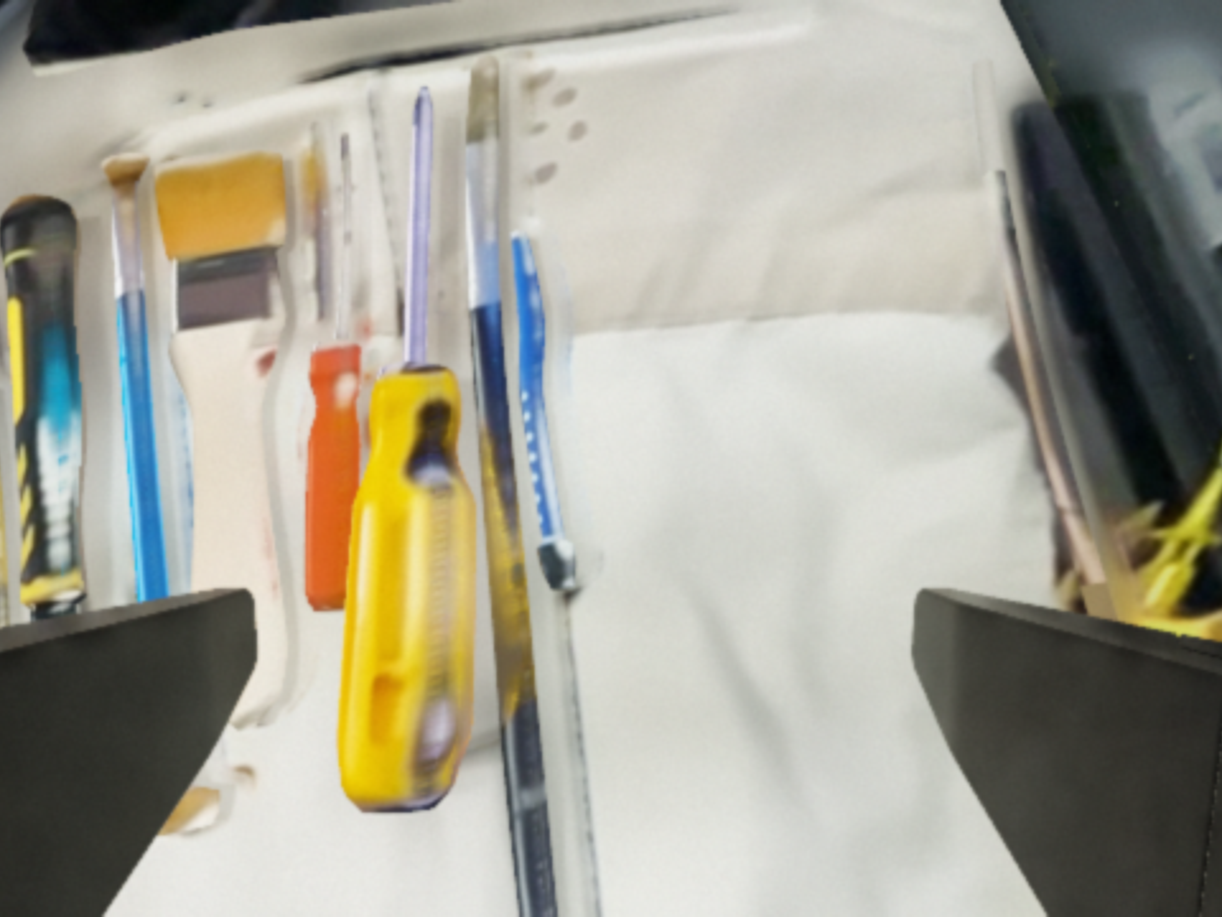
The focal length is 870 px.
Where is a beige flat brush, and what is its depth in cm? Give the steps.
Position in the image: (235, 327)
Edges: (217, 153), (262, 715)
Span in the image = √((262 - 217)² + (715 - 153)²) = 564 px
True span ≈ 14.5 cm
Depth = focal length · true span / span in the image = 870 · 14.5 / 564 = 22.4 cm
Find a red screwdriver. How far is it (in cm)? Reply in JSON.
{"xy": [337, 467], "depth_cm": 20.5}
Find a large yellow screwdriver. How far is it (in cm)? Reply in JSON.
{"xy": [421, 597], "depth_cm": 18.4}
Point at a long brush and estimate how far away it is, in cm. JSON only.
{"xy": [512, 655], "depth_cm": 19.6}
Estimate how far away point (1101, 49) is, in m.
0.24
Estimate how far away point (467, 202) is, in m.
0.23
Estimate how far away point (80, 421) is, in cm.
21.3
